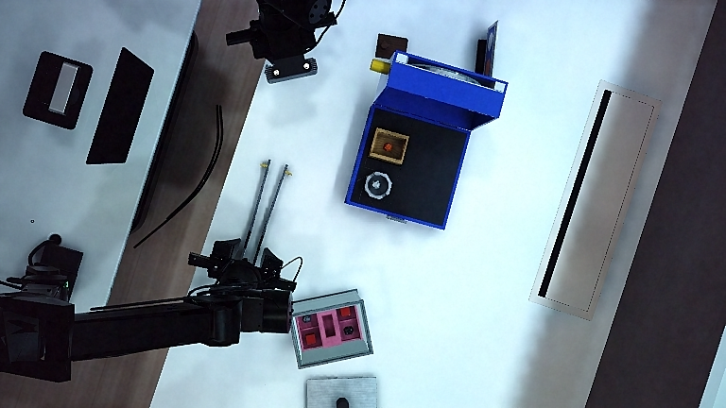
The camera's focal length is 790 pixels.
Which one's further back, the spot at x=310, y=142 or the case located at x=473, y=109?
spot at x=310, y=142

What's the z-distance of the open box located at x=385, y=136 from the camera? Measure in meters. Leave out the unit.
1.282

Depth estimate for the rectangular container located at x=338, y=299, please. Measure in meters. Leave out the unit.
1.250

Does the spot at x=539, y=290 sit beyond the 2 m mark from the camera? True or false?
false

